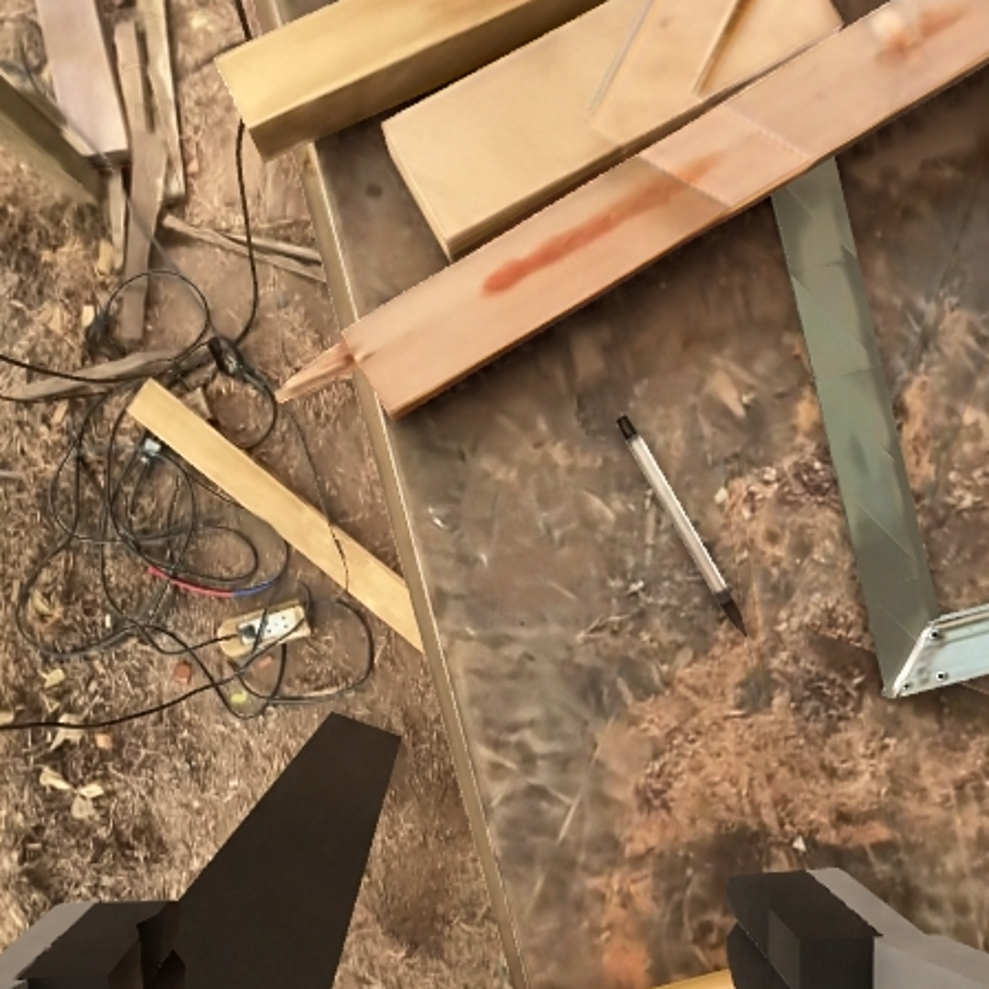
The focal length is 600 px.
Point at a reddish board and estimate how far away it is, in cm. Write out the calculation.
Position in the image: (417, 327)
Endpoints: (709, 112), (761, 200)
Size in the image = sqrt((761 - 709)^2 + (200 - 112)^2) = 102 px
Real size: about 5.2 cm
Distance from the camera = focal length * real size / size in the image = 600 * 5.2 / 102 = 30.6 cm
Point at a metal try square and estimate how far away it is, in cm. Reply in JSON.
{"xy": [901, 587], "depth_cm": 34.5}
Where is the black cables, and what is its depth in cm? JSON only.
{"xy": [150, 454], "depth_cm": 111.4}
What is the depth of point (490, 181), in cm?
30.9
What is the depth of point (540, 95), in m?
0.307
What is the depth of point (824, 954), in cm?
6.7
